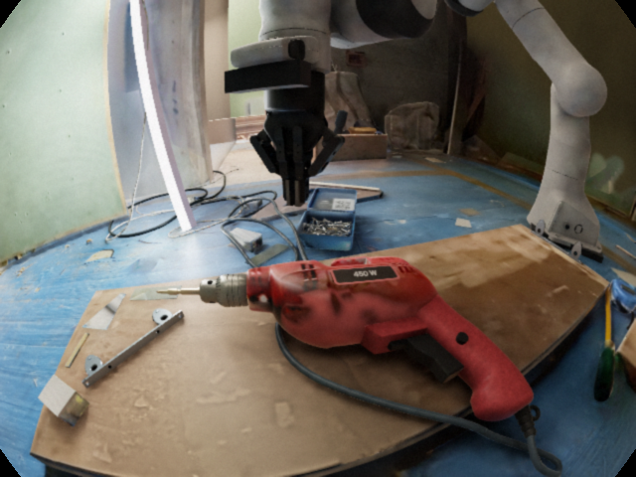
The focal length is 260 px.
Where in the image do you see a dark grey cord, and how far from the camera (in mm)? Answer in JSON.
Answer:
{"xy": [495, 437], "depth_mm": 124}

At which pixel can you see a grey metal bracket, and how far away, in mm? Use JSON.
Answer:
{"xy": [156, 315], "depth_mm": 237}

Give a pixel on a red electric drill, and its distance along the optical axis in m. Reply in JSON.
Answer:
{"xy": [398, 295], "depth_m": 0.197}

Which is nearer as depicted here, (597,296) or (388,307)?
(388,307)

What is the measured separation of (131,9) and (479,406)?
78.1cm

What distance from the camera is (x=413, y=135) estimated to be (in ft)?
4.525

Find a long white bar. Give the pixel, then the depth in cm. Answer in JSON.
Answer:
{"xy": [179, 199], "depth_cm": 46.2}

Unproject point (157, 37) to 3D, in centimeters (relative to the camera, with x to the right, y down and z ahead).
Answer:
(-48.3, -60.6, 52.0)

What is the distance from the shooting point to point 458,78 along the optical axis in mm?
1179

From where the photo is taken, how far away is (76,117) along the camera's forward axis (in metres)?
0.376

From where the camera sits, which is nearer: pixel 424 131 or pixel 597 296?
pixel 597 296

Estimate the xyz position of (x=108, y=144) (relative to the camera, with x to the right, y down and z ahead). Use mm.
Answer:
(-501, -225, 461)

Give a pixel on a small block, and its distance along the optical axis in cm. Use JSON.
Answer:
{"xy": [71, 400], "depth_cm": 11.4}

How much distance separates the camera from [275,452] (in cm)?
13.2

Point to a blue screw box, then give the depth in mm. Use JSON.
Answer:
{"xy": [334, 202], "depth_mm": 523}

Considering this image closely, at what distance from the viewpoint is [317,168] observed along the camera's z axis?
12.19 inches

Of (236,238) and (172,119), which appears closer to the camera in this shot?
(236,238)

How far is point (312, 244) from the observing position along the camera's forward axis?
41.5 cm

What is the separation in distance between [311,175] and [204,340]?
0.223m

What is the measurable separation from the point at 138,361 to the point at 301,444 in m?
0.166

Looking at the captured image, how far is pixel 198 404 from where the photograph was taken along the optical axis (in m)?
0.159

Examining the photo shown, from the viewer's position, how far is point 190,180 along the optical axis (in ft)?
2.504

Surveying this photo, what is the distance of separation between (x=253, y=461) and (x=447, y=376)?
147mm
